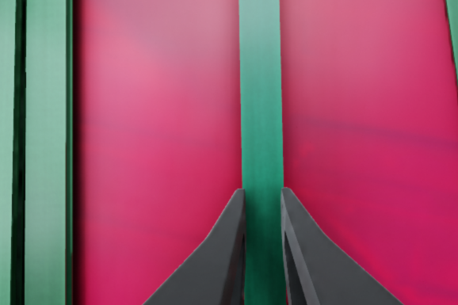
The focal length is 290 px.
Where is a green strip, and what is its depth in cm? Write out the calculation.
Location: (265, 272)
Edge pixels: (241, 127), (282, 126)
Apparent span = sqrt((282 - 241)**2 + (127 - 126)**2) = 41 px
Physical span ~ 1.6 cm
Depth = focal length * physical span / apparent span = 290 * 1.6 / 41 = 11.3 cm
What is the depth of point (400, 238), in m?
0.124
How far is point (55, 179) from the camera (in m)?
0.114
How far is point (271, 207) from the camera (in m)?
0.109
